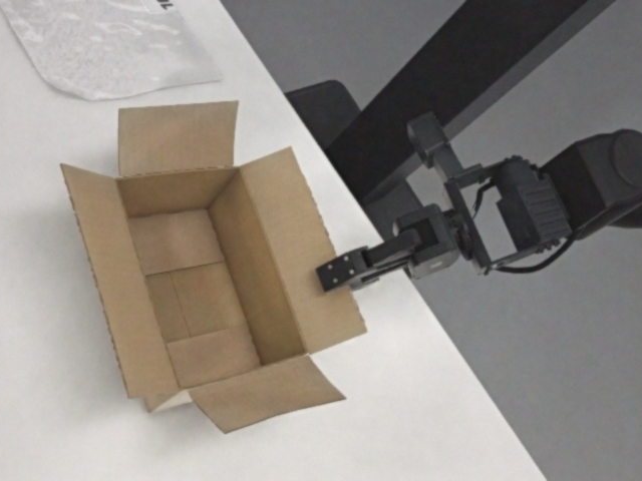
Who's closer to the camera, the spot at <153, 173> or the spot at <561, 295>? the spot at <153, 173>
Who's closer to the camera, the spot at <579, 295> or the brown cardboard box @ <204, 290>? the brown cardboard box @ <204, 290>
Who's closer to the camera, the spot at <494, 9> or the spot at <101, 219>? the spot at <101, 219>
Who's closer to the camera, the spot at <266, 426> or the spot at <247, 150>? the spot at <266, 426>
